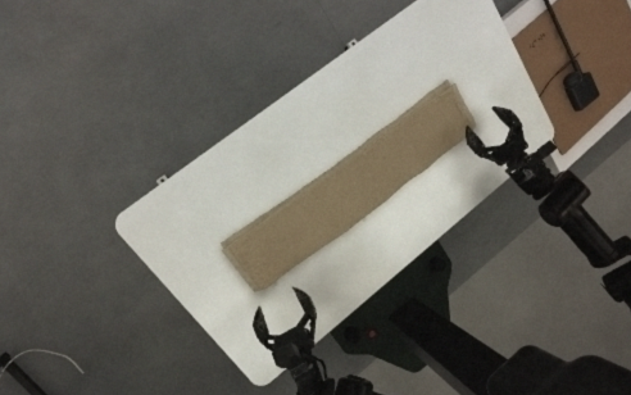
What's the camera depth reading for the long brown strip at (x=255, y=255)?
1.05 meters
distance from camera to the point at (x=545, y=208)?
1.10 meters
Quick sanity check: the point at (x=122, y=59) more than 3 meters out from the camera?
no
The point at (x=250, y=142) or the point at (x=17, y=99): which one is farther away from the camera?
the point at (x=17, y=99)
